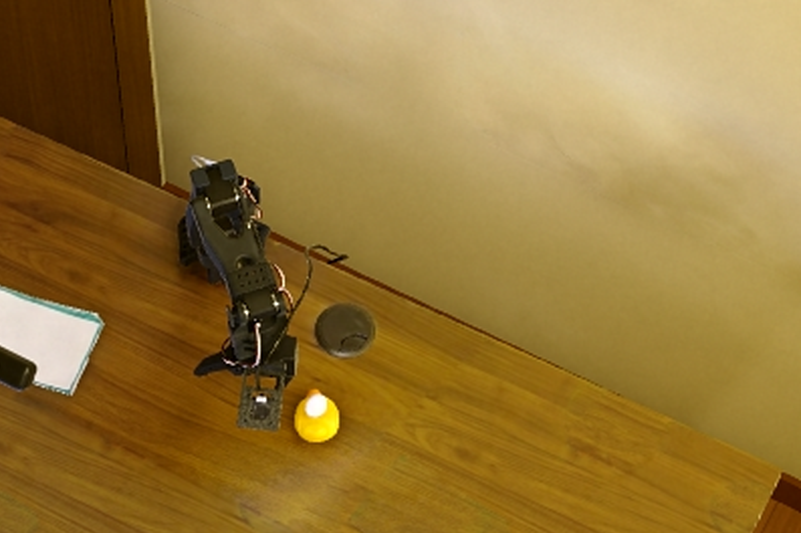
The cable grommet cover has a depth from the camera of 4.42m.
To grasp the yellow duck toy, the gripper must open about 0.05m.
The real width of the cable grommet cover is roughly 0.07m.
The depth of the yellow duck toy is 4.32m.
